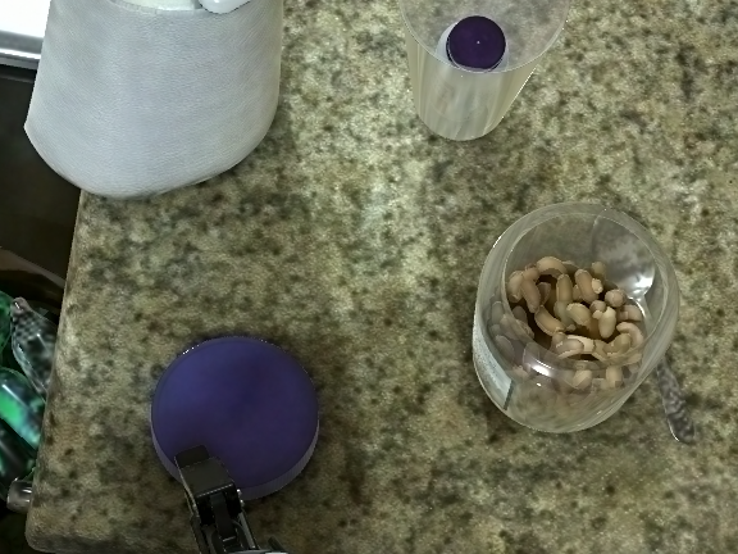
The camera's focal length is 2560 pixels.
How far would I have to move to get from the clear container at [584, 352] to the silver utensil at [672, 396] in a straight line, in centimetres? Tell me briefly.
It's about 9cm.

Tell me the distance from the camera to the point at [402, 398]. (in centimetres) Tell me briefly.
Depth: 177cm.

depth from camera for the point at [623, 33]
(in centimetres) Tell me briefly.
186cm from the camera.

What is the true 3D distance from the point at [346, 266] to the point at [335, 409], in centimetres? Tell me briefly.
Roughly 10cm.

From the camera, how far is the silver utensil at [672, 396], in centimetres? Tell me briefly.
About 177cm.

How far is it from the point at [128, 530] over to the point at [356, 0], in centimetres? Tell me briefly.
Somewhere around 42cm.

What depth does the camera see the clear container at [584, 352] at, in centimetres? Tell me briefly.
That's 172cm.

